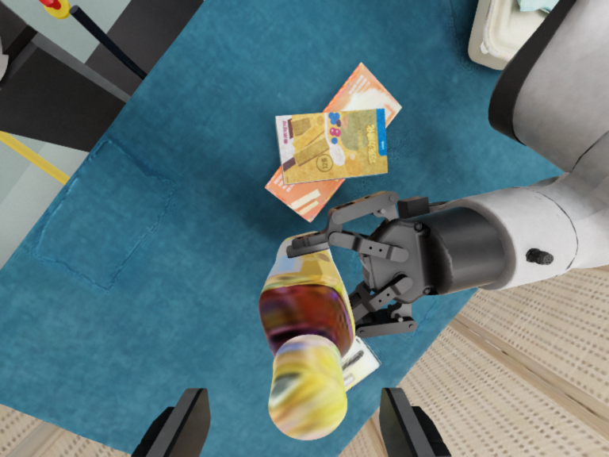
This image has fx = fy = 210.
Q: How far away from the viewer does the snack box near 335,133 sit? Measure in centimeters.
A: 28.1
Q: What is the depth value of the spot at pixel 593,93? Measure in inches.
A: 5.3
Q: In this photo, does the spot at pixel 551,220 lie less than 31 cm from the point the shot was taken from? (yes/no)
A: yes
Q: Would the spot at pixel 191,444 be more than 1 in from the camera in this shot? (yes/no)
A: yes
